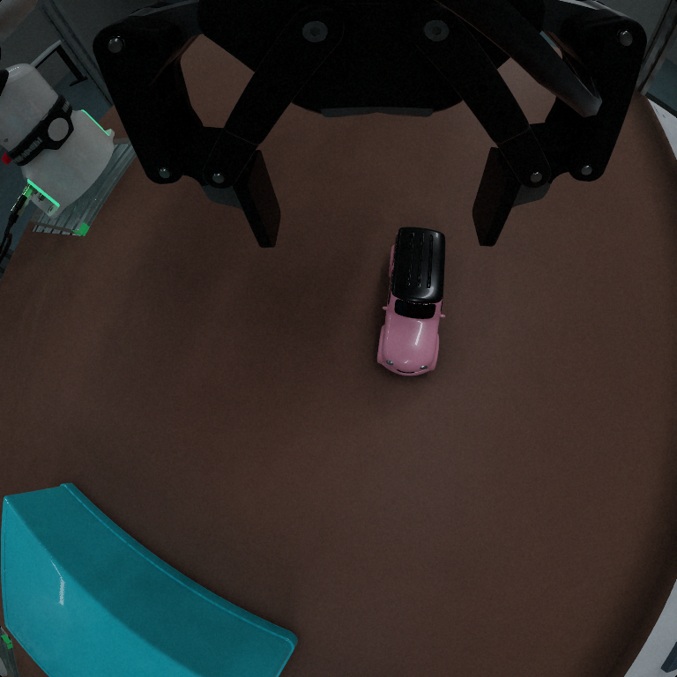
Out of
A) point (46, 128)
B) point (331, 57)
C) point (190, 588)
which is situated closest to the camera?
point (331, 57)

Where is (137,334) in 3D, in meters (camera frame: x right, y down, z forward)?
(-0.224, -0.004, 0.321)

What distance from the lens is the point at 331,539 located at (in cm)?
24.8

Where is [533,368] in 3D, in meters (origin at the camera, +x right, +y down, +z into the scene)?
(0.181, 0.027, 0.267)

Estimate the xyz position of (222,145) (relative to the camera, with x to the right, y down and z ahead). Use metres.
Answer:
(-0.034, -0.056, 0.080)

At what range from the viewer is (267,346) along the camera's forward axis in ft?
0.98

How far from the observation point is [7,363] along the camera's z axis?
1.124ft

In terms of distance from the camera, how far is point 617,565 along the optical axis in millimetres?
196

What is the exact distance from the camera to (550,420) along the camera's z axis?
25.2 cm

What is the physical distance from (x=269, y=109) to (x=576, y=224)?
1.265 feet

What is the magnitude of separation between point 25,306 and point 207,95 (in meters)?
0.48

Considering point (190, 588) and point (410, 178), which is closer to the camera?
point (190, 588)

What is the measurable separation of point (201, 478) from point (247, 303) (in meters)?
0.18

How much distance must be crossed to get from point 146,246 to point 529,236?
0.45 m

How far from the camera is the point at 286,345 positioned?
29.8 cm

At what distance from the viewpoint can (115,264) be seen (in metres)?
0.35

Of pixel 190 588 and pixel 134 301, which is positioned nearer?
pixel 190 588

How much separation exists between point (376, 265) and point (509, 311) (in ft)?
0.45

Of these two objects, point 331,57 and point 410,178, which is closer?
point 331,57

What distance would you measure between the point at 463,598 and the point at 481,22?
34.5 centimetres

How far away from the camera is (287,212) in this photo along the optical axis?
1.113 feet

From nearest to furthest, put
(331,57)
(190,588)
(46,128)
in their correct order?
(331,57), (190,588), (46,128)

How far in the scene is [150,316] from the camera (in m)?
0.33
